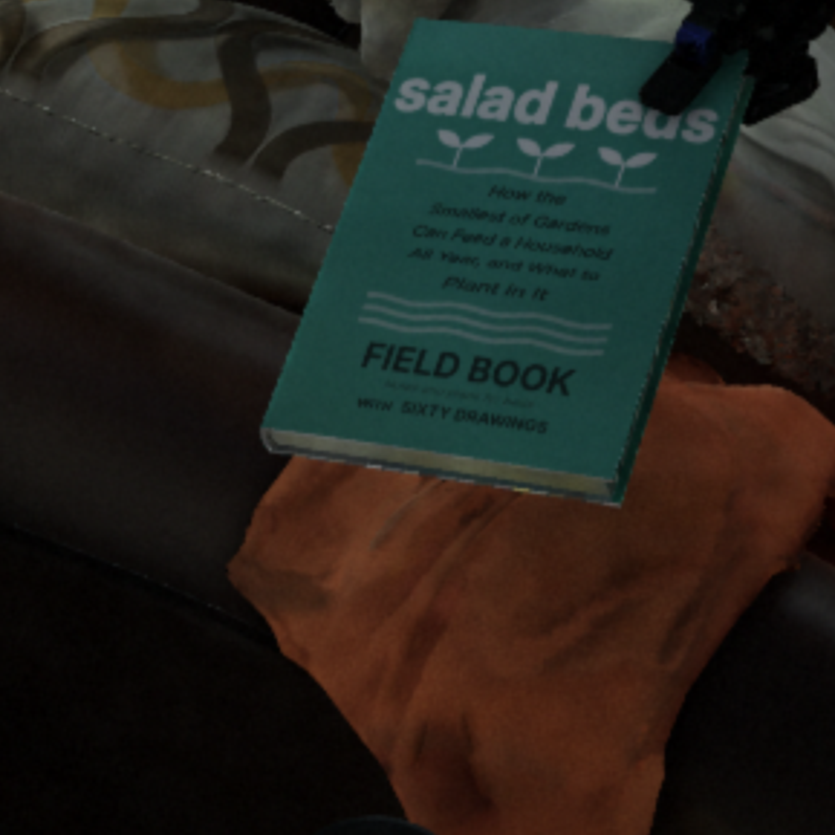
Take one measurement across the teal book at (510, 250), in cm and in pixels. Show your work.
Real size ≈ 16.1 cm
Edge pixels: (347, 199), (684, 306)
Apparent size = √((684 − 347)² + (306 − 199)²) = 354 px
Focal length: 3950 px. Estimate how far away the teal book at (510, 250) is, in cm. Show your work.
Depth = focal length × real size / apparent size = 3950 × 16.1 / 354 = 179.6 cm
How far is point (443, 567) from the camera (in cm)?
176.0
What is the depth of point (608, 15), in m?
2.019
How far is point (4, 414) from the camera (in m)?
1.885
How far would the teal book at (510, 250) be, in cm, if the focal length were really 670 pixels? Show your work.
Depth = focal length × real size / apparent size = 670 × 16.1 / 354 = 30.5 cm
